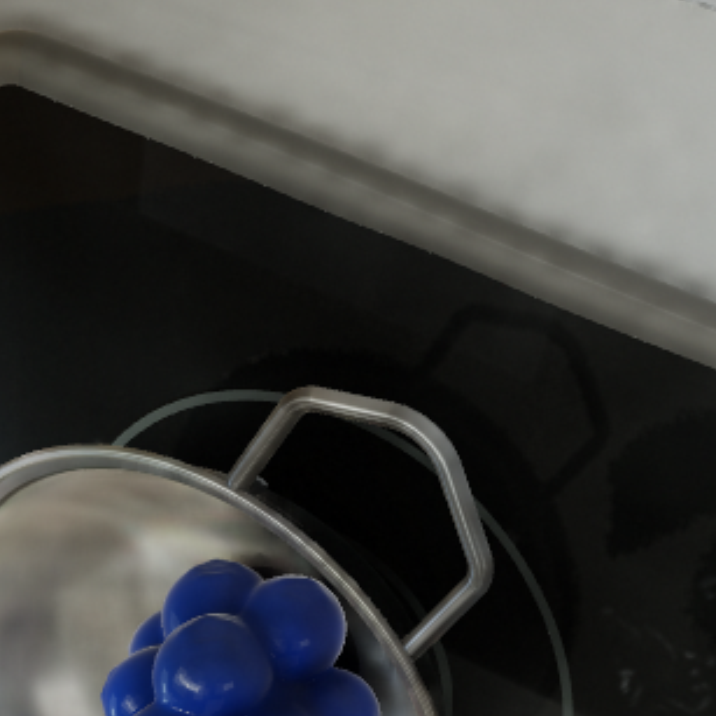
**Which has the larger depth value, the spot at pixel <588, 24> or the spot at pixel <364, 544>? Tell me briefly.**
the spot at pixel <364, 544>

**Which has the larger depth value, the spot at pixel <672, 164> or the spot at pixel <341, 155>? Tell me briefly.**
the spot at pixel <341, 155>

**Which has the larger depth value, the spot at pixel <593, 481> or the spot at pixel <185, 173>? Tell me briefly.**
the spot at pixel <185, 173>

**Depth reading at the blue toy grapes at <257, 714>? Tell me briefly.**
Around 153 mm.

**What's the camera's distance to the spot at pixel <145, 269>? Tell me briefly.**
172 mm, roughly.

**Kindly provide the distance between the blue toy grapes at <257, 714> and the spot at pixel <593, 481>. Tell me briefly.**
Around 66 mm.

